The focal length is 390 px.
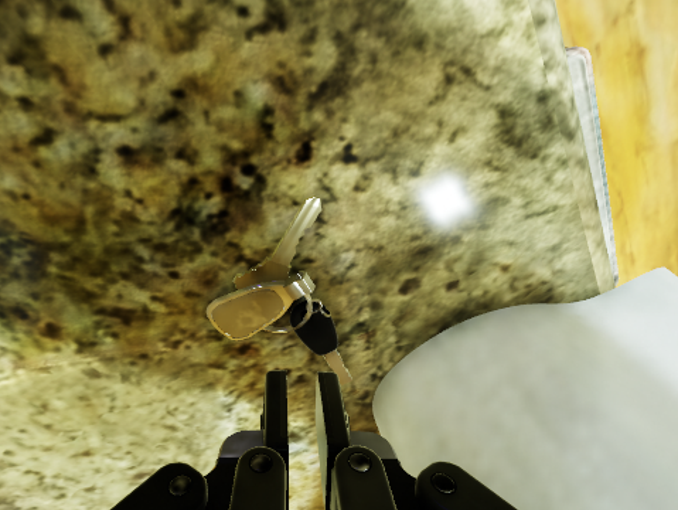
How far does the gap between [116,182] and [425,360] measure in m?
0.157

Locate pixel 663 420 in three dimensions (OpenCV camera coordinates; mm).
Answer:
(111, 55, 161)

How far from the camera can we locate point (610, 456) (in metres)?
0.151

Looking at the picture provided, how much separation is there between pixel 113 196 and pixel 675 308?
250 millimetres

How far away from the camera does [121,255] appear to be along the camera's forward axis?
0.133 m

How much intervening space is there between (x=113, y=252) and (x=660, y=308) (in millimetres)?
243

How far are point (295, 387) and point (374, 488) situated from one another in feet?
0.363

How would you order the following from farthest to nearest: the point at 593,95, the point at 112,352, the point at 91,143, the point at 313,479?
1. the point at 593,95
2. the point at 313,479
3. the point at 112,352
4. the point at 91,143

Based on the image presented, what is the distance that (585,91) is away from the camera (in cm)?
50.7

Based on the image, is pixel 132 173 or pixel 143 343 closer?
pixel 132 173

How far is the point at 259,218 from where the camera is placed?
0.458 feet

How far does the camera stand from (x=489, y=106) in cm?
13.9

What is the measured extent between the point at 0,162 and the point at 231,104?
7.3 centimetres

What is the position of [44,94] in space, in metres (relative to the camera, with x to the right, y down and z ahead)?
(-0.085, -0.047, 0.096)

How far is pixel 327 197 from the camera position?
0.467 feet

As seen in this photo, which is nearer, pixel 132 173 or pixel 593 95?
pixel 132 173

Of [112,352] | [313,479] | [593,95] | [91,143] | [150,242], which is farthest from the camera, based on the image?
[593,95]

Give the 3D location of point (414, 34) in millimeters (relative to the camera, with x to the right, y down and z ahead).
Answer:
(22, -69, 117)

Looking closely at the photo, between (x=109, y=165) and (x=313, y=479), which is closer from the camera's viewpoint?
(x=109, y=165)

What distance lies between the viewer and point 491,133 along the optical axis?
0.145m

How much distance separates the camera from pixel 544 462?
15.5 cm

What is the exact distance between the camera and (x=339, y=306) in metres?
0.176

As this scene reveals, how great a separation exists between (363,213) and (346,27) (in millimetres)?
66
